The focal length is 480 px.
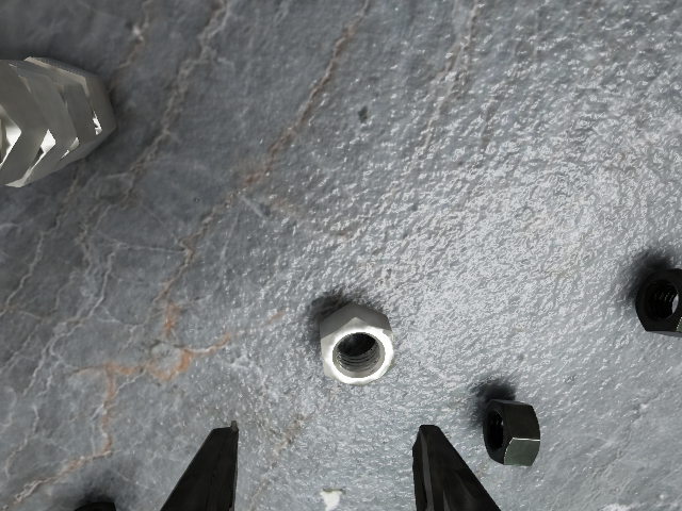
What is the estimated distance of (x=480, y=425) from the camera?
187 millimetres

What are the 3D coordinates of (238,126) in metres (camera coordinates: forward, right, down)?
(0.141, -0.030, -0.038)

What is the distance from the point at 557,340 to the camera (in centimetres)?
17.5

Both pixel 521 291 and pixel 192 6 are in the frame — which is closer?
pixel 192 6

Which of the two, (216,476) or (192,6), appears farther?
(192,6)

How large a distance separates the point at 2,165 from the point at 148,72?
2.22 inches

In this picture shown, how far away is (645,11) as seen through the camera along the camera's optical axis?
0.451 ft

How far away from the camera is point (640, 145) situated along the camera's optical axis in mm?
151

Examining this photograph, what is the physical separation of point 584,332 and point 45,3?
0.646ft

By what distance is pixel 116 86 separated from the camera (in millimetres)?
134

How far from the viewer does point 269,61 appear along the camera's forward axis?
0.135m

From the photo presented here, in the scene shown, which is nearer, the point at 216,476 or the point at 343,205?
the point at 216,476

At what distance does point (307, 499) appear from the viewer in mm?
194

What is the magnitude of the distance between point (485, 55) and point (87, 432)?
0.606 ft

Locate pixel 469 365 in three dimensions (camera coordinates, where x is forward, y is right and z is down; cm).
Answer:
(17.7, 4.7, 4.0)

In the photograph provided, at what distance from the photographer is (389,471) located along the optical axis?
192 millimetres

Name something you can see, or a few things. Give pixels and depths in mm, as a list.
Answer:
- black nut (515, 447): 165 mm
- silver nut (100, 101): 129 mm

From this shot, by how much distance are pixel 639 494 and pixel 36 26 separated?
0.277 m
